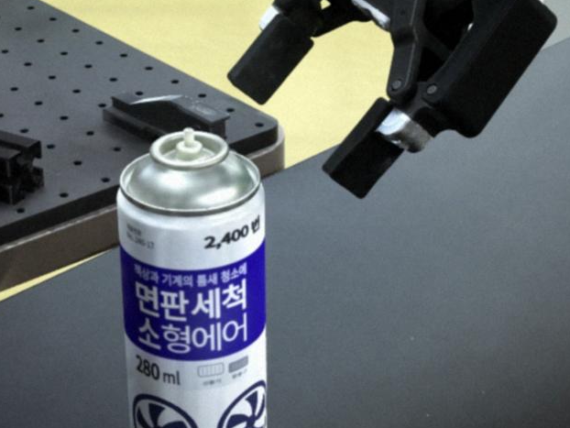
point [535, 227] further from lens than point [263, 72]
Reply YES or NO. YES
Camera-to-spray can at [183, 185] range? ~648 mm
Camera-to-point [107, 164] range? ~1005 mm
